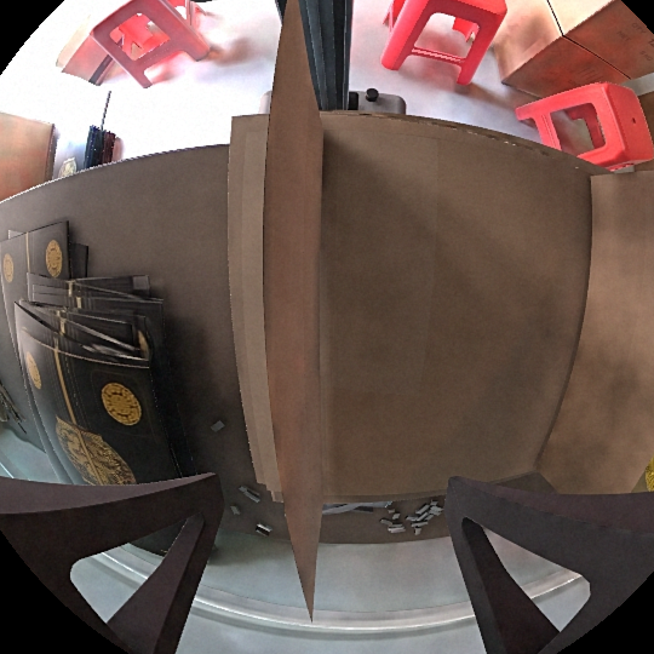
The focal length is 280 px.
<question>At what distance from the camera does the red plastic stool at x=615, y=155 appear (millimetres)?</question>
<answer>425 mm.</answer>
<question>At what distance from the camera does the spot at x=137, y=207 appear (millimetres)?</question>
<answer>255 mm.</answer>
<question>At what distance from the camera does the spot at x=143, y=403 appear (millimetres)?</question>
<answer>249 mm.</answer>
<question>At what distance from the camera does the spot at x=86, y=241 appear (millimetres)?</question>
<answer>268 mm.</answer>
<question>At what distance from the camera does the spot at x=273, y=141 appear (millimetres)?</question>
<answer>60 mm.</answer>
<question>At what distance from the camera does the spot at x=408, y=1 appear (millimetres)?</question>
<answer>393 mm.</answer>
